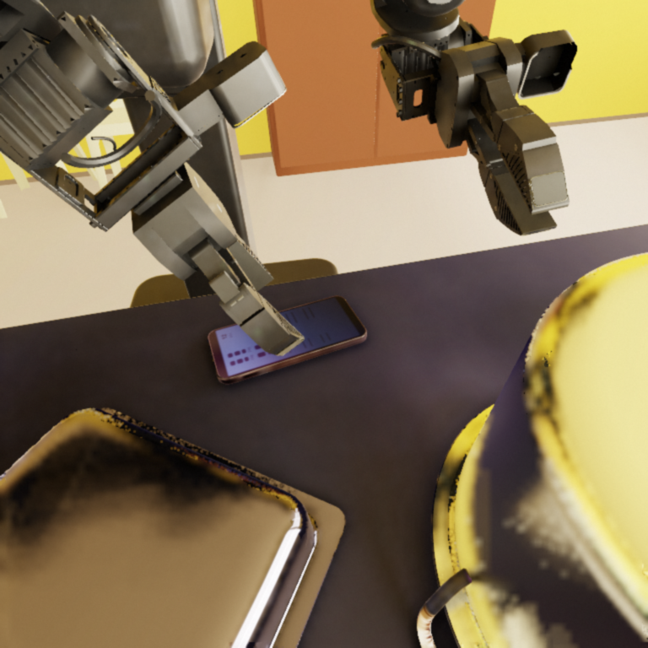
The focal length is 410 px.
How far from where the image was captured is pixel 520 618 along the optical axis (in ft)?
0.625

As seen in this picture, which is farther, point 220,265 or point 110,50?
point 220,265

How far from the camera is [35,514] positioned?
27.2cm

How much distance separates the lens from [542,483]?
158mm

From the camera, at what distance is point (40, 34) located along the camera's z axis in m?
0.245

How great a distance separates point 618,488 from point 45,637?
28.6cm

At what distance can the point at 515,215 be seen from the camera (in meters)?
0.331

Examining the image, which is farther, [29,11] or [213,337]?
[213,337]

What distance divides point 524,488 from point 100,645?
9.10 inches

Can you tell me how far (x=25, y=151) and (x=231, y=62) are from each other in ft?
0.474

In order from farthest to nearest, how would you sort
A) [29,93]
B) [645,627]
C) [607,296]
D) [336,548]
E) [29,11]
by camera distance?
[336,548] → [29,93] → [29,11] → [607,296] → [645,627]

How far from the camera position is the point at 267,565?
246mm

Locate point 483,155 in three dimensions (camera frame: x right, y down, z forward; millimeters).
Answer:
(141, -149, 364)

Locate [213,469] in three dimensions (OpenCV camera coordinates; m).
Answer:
(-0.079, 0.103, 0.292)

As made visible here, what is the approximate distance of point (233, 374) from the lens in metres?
0.411

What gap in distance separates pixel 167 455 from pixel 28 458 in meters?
0.104

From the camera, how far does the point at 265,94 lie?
0.925 ft

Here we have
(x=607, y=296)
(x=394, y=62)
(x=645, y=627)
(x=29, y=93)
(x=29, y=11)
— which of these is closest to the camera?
(x=645, y=627)

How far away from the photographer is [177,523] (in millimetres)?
264

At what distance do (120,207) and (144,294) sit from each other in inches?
35.57

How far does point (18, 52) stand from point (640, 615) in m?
0.372

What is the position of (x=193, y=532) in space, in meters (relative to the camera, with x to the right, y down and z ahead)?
(-0.082, 0.131, 0.259)

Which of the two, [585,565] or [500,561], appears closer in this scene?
[585,565]
